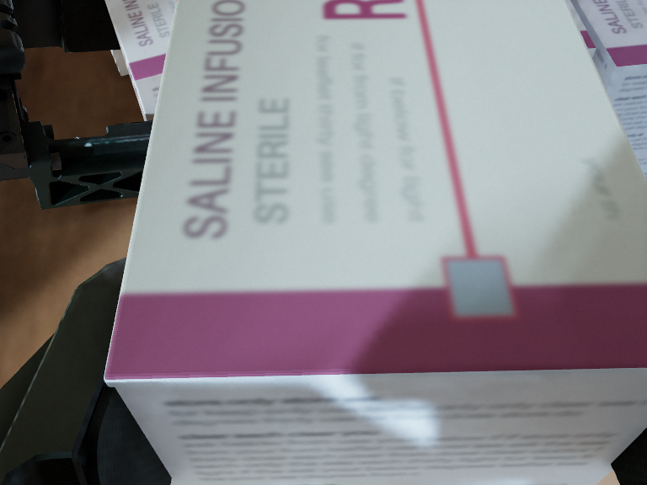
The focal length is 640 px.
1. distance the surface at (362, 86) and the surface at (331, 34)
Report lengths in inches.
0.5in
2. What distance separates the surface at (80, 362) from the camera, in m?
0.065m
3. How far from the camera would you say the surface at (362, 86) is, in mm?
89mm
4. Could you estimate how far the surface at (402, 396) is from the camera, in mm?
67mm
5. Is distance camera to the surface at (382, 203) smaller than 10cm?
Yep
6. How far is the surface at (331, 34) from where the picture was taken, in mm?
96mm
